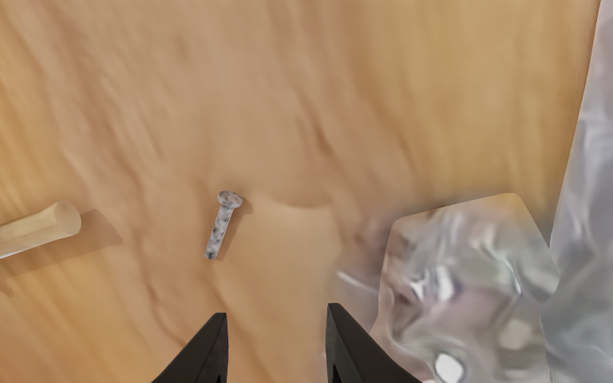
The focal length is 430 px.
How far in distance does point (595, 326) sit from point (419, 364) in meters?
0.067

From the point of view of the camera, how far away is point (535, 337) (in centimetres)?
14.4

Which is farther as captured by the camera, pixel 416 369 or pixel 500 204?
pixel 416 369

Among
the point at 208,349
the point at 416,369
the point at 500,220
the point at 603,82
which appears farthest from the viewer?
the point at 416,369

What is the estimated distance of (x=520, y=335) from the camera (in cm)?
14.2

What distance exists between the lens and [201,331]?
9.5 centimetres

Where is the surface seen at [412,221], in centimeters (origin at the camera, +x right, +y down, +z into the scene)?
(3.9, 1.1, 15.7)

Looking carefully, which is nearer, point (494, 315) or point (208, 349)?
point (208, 349)

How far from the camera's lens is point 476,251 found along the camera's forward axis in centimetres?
14.8

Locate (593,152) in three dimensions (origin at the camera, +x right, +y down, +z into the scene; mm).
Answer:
(93, -13, 140)

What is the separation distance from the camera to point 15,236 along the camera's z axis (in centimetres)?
13.6

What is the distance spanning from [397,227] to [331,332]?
0.224 feet

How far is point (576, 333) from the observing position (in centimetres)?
13.7

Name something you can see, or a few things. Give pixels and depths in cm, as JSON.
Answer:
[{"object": "mottled grey bolt", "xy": [215, 240], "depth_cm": 15.5}]

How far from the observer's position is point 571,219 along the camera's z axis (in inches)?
6.15

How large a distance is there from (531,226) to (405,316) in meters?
0.055

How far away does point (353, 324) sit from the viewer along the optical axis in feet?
0.306

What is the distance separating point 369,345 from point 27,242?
0.379 feet
